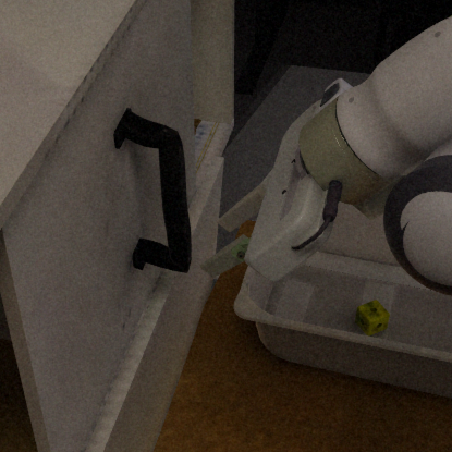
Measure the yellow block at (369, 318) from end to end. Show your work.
Real span ≈ 4.8 cm
Opposite edges: (357, 323), (387, 311)
Apparent span = sqrt((387 - 357)^2 + (323 - 311)^2) = 32 px
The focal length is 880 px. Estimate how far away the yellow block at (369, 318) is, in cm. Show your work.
Depth = focal length * real span / apparent span = 880 * 4.8 / 32 = 132.0 cm
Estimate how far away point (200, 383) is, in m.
1.263
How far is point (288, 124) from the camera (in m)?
2.019
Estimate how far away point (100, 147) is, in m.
0.814
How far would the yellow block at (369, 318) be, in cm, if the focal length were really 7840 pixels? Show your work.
Depth = focal length * real span / apparent span = 7840 * 4.8 / 32 = 1176.0 cm
